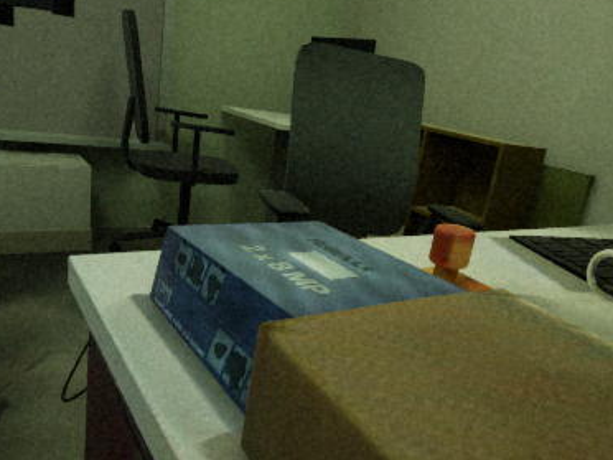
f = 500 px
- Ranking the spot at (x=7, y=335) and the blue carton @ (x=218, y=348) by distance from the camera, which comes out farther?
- the spot at (x=7, y=335)
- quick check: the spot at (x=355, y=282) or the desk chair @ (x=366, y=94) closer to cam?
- the spot at (x=355, y=282)
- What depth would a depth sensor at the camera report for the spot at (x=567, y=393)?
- 0.226m
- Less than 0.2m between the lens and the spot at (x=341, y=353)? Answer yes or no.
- no
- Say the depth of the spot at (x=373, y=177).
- 1.640m
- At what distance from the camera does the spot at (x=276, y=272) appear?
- 0.348m
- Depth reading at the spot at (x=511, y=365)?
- 0.245m
